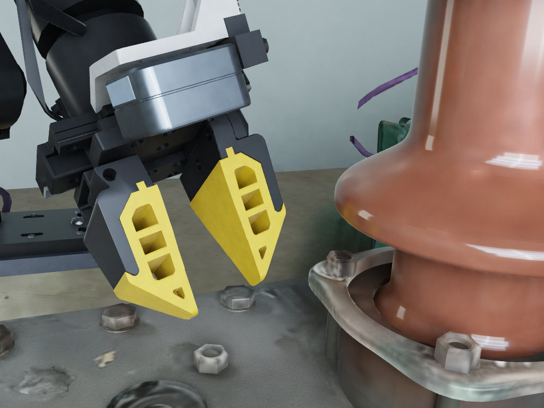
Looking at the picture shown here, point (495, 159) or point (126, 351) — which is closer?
point (495, 159)

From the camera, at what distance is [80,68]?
27.3cm

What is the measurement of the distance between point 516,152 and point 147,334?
8.39 inches

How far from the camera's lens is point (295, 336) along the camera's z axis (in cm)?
33.3

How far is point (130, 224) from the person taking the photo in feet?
0.821

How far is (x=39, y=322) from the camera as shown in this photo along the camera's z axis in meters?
0.335

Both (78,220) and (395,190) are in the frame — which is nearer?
(395,190)

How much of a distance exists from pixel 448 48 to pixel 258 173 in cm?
10.2

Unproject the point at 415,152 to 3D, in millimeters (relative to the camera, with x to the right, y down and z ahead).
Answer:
(61, -22, 249)

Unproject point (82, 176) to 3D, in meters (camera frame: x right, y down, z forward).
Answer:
(-0.086, -0.013, 0.269)

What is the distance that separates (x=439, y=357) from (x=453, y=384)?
0.014m

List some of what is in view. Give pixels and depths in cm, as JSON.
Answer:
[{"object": "steel nut", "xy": [213, 356], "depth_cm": 30.5}, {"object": "clamp nut", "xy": [335, 264], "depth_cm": 29.2}]

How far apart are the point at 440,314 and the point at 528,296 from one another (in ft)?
0.120

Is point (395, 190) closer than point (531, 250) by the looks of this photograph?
No

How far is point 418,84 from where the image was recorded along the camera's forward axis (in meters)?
0.253

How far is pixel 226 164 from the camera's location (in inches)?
10.76

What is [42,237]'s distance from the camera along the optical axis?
420 millimetres

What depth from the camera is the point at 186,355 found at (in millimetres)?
310
